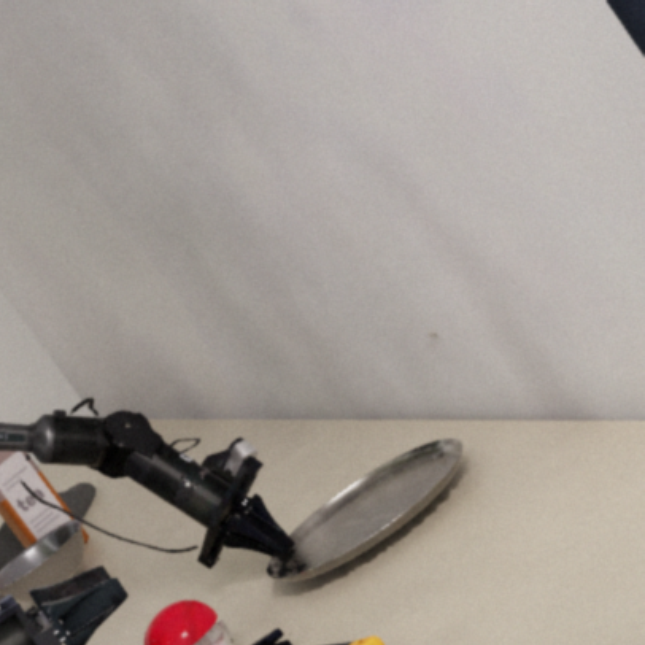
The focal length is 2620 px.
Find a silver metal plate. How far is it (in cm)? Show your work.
Location: (407, 482)
Edge pixels: (270, 576), (462, 448)
Apparent span = √((462 − 270)² + (576 − 448)²) = 231 px
True span ≈ 25.7 cm
Distance from the camera = focal length × true span / apparent span = 2620 × 25.7 / 231 = 291.5 cm
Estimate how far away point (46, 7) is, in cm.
341.3
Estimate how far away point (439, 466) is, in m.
2.925
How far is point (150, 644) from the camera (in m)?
2.853
